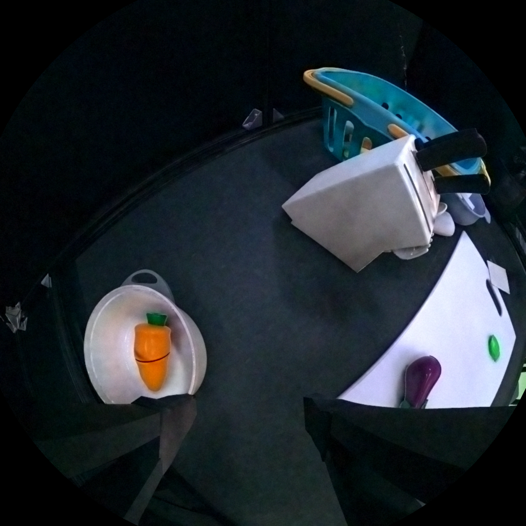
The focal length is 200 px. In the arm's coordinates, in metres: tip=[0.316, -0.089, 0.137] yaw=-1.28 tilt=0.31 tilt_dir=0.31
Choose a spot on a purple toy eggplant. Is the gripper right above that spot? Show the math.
Purple toy eggplant: pixel (420, 389)
Going straight down, the gripper lands at: (257, 368)
Gap right in the picture ≈ 0.159 m
Gap up in the picture ≈ -0.039 m
Picture right, in the arm's axes = (cos(yaw), sin(yaw)) = (cos(-1.28), sin(-1.28)) = (0.287, -0.958)
Picture up, in the arm's axes = (-sin(yaw), cos(yaw)) = (0.958, 0.287)
Move = gap right · picture right + gap up · picture up = 0.159 · (0.287, -0.958) + (-0.039) · (0.958, 0.287) = (0.008, -0.164) m
New position = tip + move = (0.316, -0.089) + (0.008, -0.164) = (0.324, -0.253) m
Length of the move = √(0.008² + (-0.164)²) = 0.164 m
Lined up (within 0.02 m)? 0.164 ≥ 0.02, so no
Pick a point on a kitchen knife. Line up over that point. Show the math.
Kitchen knife: pixel (433, 159)
Going straight down, the gripper lands at: (257, 368)
Gap right in the picture ≈ 0.122 m
Gap up in the picture ≈ 0.126 m
Picture right, in the arm's axes = (cos(yaw), sin(yaw)) = (cos(-1.28), sin(-1.28)) = (0.287, -0.958)
Picture up, in the arm's axes = (-sin(yaw), cos(yaw)) = (0.958, 0.287)
Move = gap right · picture right + gap up · picture up = 0.122 · (0.287, -0.958) + 0.126 · (0.958, 0.287) = (0.156, -0.081) m
New position = tip + move = (0.316, -0.089) + (0.156, -0.081) = (0.472, -0.170) m
Length of the move = √(0.156² + (-0.081)²) = 0.176 m
Lined up already (within 0.02 m)? 0.176 ≥ 0.02, so no
